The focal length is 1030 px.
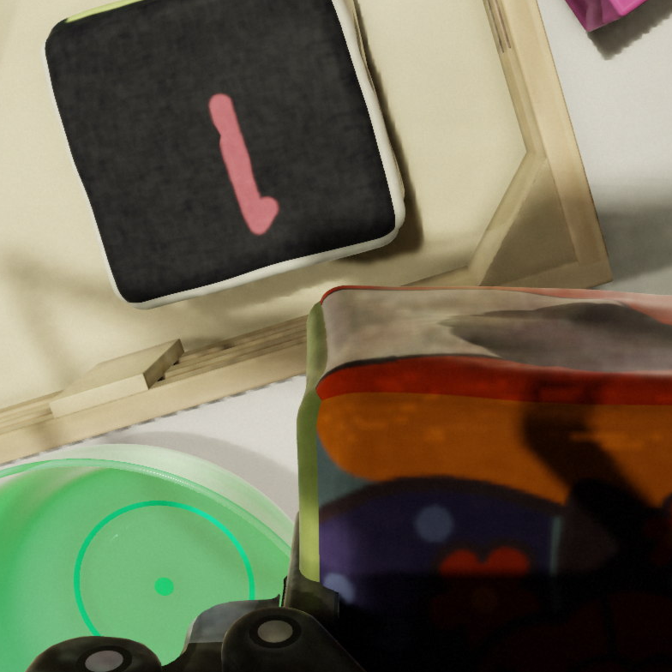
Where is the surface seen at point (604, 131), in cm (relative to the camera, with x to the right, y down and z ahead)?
(8.5, -6.5, 32.7)

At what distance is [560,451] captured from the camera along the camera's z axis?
0.408 feet

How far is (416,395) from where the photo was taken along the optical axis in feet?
0.42

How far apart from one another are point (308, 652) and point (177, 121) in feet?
0.56

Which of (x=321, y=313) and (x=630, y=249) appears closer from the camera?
(x=321, y=313)

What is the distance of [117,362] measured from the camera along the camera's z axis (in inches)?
13.31

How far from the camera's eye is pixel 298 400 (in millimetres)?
353

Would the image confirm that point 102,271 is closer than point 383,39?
No

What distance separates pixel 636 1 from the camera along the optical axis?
0.877ft

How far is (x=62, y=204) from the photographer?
0.34 meters

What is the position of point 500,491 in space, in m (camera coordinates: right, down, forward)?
(0.020, 0.019, 0.127)

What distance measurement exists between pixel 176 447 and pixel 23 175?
0.11 metres

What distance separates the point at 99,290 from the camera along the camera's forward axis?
0.34 m

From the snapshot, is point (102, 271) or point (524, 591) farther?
point (102, 271)

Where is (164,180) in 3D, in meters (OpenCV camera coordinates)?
(-0.043, -0.039, 0.258)

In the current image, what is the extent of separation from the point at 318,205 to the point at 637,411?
0.14m

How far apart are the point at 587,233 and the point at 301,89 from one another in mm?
89

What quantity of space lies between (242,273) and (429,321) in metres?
0.11

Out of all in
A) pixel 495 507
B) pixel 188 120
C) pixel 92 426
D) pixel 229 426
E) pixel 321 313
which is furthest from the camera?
pixel 229 426

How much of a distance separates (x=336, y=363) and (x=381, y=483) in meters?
0.02

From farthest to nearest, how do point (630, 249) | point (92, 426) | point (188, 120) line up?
1. point (630, 249)
2. point (92, 426)
3. point (188, 120)

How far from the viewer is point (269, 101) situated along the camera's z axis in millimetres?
251

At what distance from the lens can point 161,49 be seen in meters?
0.25
